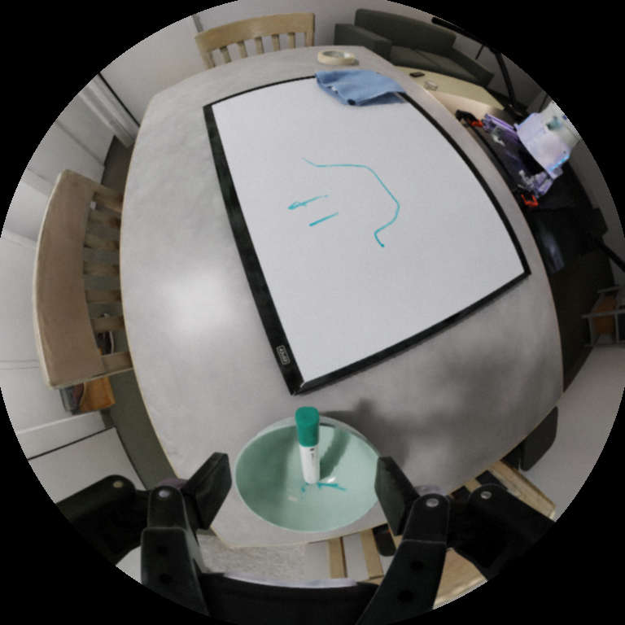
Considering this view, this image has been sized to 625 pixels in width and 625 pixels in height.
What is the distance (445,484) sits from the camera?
0.752ft

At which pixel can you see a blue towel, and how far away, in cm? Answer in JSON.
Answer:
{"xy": [353, 86], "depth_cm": 27.0}

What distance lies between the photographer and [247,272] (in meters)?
0.245

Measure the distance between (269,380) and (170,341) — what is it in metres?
0.147

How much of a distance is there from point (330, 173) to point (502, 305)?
325 millimetres

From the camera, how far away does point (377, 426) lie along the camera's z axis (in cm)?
24.3

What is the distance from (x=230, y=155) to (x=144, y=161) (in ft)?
0.787

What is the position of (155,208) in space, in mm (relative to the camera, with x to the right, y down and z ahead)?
(-262, -173, 277)

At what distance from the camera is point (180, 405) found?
0.246m

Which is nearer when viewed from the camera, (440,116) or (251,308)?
(251,308)

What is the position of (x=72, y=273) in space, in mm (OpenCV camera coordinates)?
(-404, -67, 210)

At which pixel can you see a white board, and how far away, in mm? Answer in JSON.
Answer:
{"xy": [323, 206], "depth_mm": 255}

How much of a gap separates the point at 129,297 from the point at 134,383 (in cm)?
116.0

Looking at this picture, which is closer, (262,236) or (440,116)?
(262,236)

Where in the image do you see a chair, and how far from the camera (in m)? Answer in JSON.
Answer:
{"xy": [71, 347], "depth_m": 0.175}

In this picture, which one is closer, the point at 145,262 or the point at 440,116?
the point at 145,262

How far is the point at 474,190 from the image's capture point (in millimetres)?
260

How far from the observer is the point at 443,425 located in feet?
0.790

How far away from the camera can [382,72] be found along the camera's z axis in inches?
12.60

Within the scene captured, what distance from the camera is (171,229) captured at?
0.891ft
